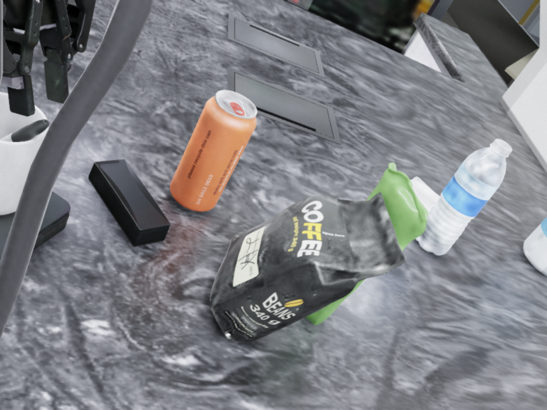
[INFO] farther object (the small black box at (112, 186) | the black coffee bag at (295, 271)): The small black box.
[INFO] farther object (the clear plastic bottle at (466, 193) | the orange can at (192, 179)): The clear plastic bottle.
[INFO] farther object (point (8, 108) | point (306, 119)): Point (306, 119).
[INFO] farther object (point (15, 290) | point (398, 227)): Point (398, 227).
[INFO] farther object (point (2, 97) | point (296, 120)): Point (296, 120).
